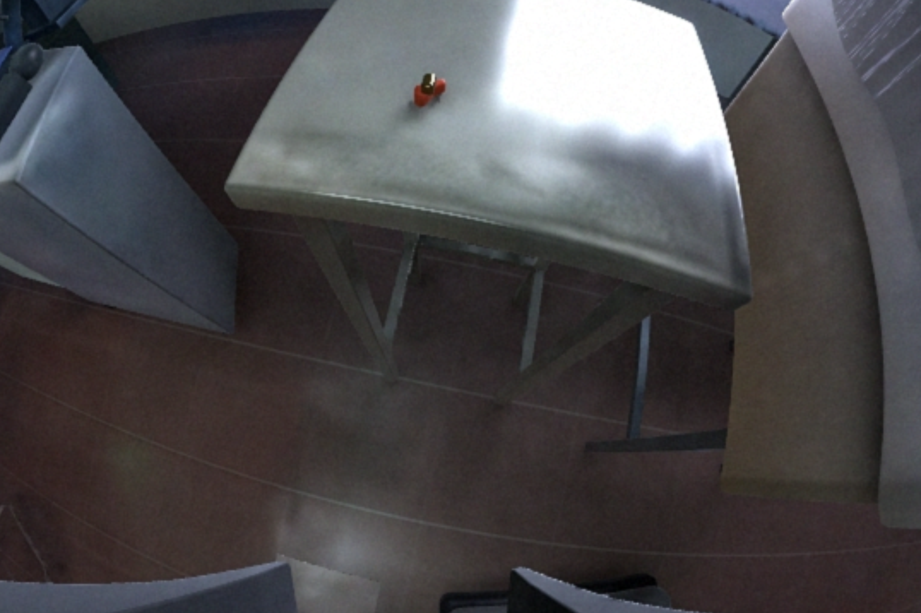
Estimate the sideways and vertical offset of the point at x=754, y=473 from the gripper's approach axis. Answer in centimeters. right: 27.4 centimeters, down: 5.6 centimeters
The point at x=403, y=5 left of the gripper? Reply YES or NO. YES
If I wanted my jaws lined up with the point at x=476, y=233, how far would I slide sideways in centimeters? right: 2.9 centimeters
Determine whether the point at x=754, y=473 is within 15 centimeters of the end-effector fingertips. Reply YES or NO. NO
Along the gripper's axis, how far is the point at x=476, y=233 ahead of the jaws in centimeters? 13.7 centimeters
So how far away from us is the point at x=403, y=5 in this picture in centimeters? 24.3 centimeters
